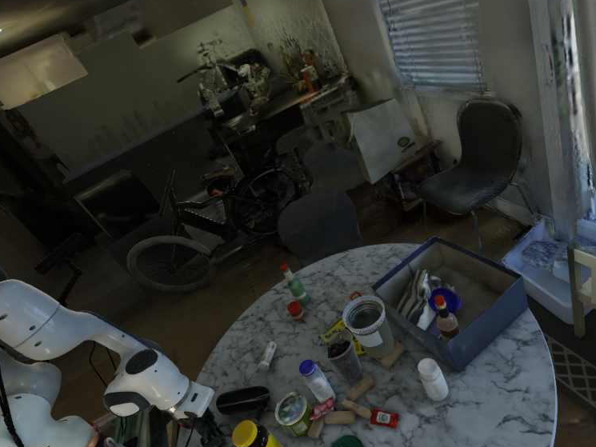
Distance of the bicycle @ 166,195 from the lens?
Around 2.67 m.

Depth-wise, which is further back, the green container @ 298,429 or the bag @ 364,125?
The bag.

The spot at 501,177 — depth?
Around 1.94 m.

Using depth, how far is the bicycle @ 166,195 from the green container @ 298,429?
Around 2.06 m.

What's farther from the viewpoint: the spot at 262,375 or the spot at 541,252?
The spot at 541,252.

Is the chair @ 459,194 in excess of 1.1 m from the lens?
Yep.

